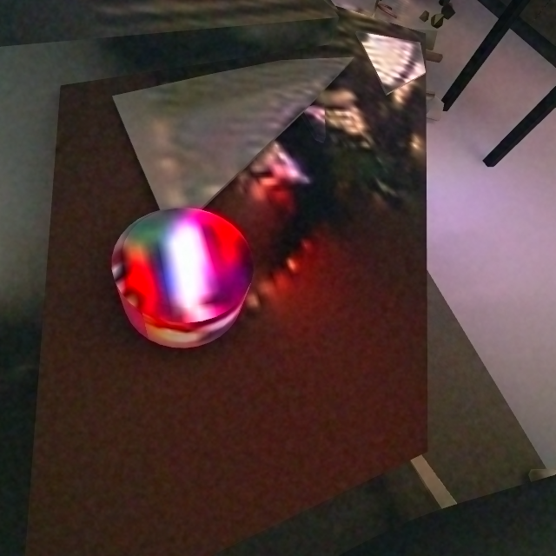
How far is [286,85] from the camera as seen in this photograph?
0.705 ft

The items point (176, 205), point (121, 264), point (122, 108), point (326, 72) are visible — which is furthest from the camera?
point (326, 72)

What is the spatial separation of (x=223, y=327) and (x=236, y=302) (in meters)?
0.016

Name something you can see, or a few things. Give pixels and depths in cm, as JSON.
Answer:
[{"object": "shiny short cylinder", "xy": [210, 264], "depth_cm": 10.0}, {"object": "triangular sheet", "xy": [191, 115], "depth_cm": 17.6}]

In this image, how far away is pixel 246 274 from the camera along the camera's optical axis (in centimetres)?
10.3

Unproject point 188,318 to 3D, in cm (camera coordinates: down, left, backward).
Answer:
(1.2, 2.6, -9.2)

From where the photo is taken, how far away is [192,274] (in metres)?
0.097

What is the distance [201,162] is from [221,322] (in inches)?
3.63

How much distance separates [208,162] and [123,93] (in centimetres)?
6.5

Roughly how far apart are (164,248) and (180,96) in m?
0.127

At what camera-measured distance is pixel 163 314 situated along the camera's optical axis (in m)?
0.090

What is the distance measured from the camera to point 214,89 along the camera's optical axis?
19.4 cm

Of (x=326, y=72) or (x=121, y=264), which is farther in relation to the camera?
(x=326, y=72)

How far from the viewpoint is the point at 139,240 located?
0.321 feet

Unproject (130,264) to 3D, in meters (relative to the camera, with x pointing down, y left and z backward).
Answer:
(-0.004, 0.043, -0.093)

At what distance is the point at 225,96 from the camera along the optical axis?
193 mm

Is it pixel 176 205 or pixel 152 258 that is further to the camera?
pixel 176 205

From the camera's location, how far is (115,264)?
0.094 m
